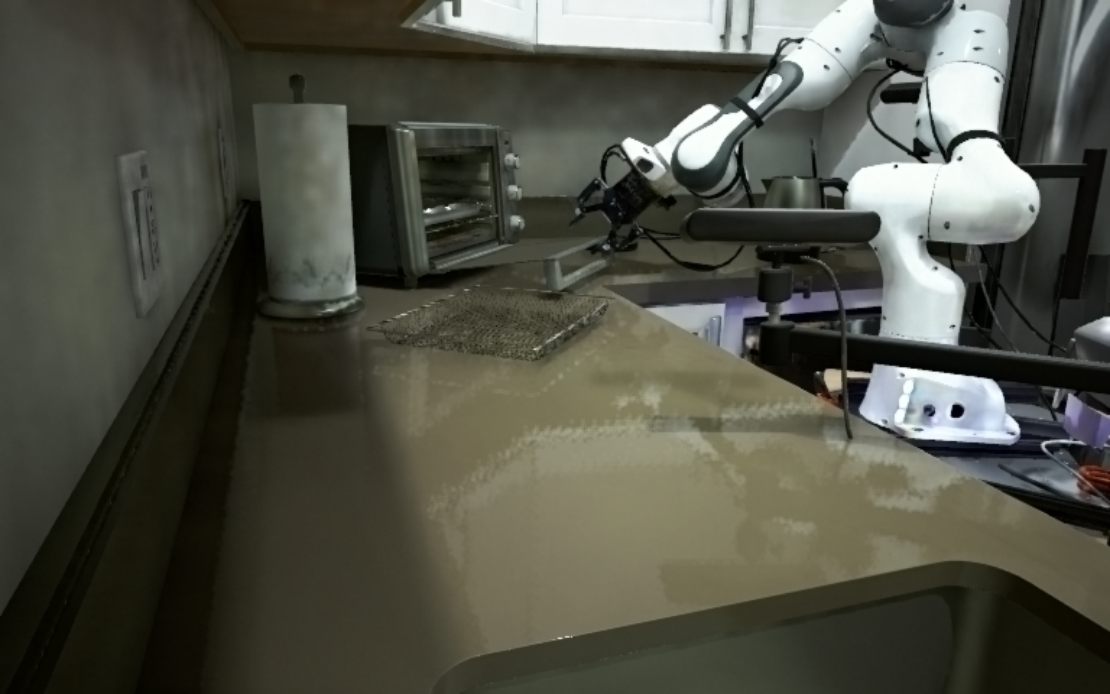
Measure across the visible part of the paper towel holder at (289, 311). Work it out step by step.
True span ≈ 16.0 cm
Edge pixels: (257, 308), (366, 304)
Apparent span = √((366 - 257)² + (308 - 304)²) = 109 px
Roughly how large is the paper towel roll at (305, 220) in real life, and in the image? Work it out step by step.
True span ≈ 28.8 cm
Edge pixels: (299, 102), (310, 306)
Apparent span = √((310 - 299)² + (306 - 102)²) = 204 px
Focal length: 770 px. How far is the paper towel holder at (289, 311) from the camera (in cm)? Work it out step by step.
Distance from the camera = focal length · true span / apparent span = 770 · 16.0 / 109 = 113.0 cm
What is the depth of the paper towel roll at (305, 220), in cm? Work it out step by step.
Distance from the camera = focal length · true span / apparent span = 770 · 28.8 / 204 = 108.7 cm
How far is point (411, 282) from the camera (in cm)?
135.1
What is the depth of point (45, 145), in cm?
36.5
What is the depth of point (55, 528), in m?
0.332
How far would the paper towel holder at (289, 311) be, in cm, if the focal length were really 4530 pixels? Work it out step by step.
Distance from the camera = focal length · true span / apparent span = 4530 · 16.0 / 109 = 665.0 cm
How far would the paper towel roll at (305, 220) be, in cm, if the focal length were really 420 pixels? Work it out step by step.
Distance from the camera = focal length · true span / apparent span = 420 · 28.8 / 204 = 59.3 cm
